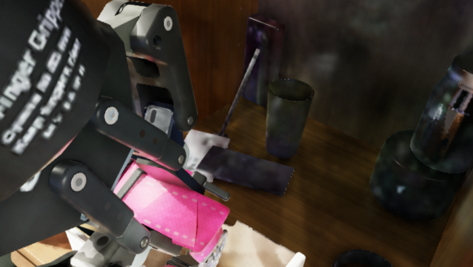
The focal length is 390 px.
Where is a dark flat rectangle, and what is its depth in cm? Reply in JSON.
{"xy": [250, 168], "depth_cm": 45.9}
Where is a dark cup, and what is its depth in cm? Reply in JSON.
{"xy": [284, 139], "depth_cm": 47.2}
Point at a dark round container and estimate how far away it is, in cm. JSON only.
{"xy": [427, 188], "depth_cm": 40.3}
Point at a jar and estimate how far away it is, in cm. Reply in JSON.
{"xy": [455, 126], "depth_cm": 37.1}
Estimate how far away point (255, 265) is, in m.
0.315
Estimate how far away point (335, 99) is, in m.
0.538
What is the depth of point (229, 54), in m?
0.525
